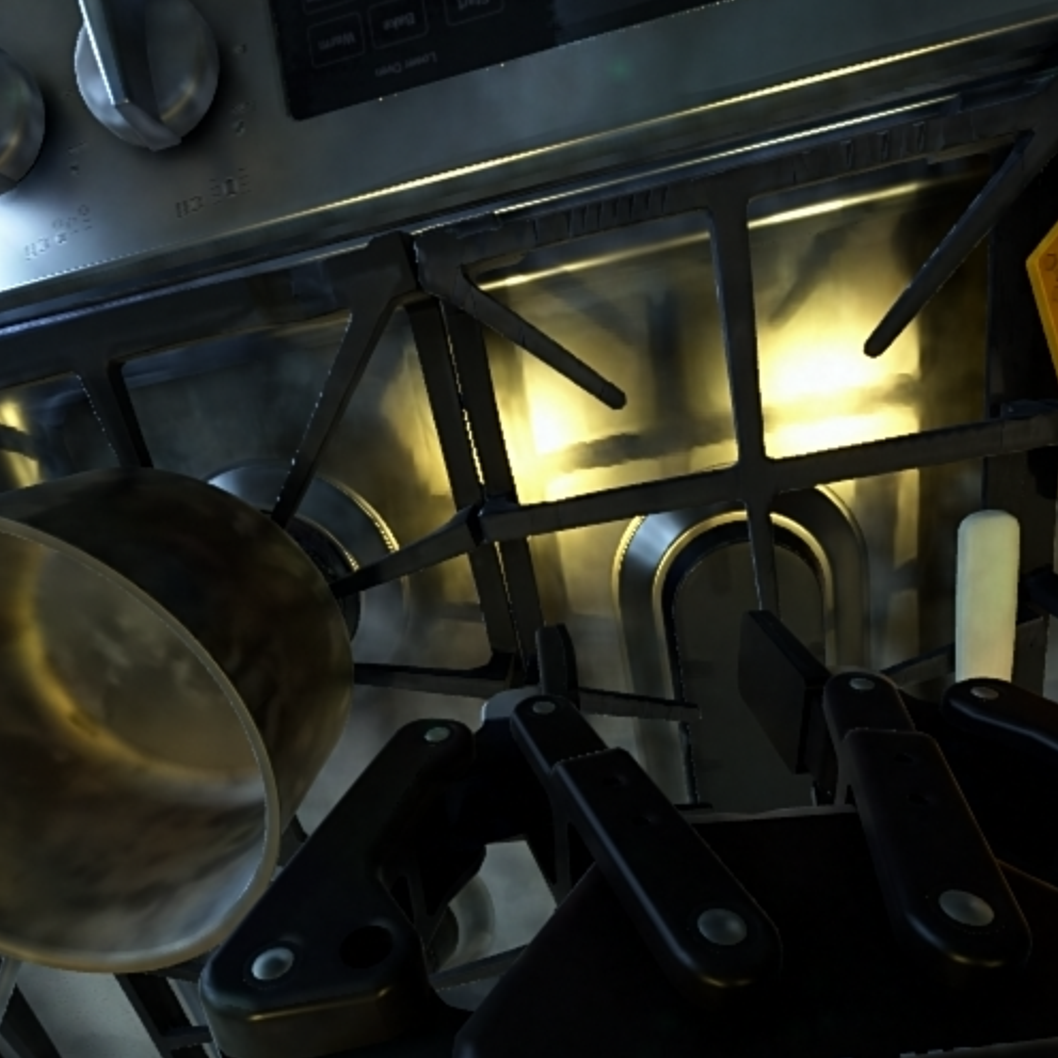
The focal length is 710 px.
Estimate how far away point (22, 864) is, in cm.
28.3
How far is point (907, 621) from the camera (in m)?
0.36
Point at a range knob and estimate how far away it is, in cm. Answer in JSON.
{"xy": [129, 75], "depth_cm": 23.5}
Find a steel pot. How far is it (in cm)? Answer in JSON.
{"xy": [90, 760], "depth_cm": 33.3}
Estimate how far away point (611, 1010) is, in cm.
7.3
